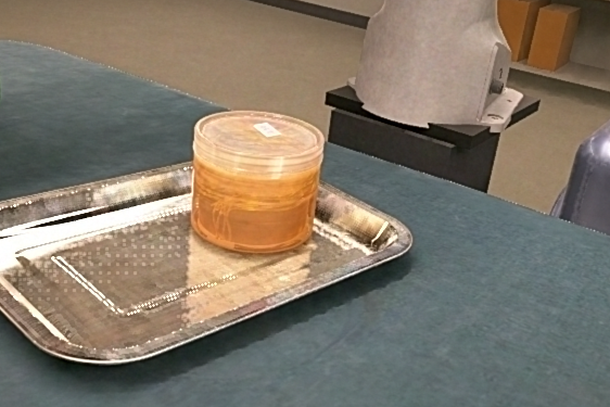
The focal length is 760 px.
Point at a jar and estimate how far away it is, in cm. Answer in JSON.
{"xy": [269, 224], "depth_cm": 47.6}
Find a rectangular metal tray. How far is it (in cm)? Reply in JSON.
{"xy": [56, 255], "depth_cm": 45.5}
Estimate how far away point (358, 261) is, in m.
0.462
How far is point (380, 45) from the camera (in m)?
0.774
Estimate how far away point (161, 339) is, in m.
0.366
